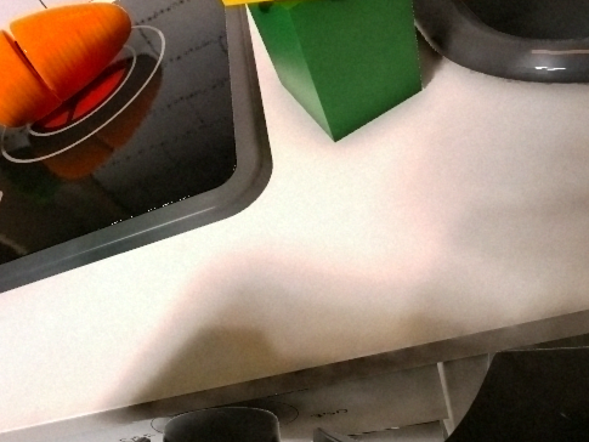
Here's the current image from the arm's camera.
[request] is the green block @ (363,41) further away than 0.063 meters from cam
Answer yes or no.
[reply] Yes.
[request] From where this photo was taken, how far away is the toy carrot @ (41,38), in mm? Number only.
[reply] 143
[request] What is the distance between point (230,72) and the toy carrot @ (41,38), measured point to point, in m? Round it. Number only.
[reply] 0.08
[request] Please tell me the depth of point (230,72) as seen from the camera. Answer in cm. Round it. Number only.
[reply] 14
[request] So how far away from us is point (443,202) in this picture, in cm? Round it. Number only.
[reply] 9
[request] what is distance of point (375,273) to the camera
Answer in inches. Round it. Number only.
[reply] 3
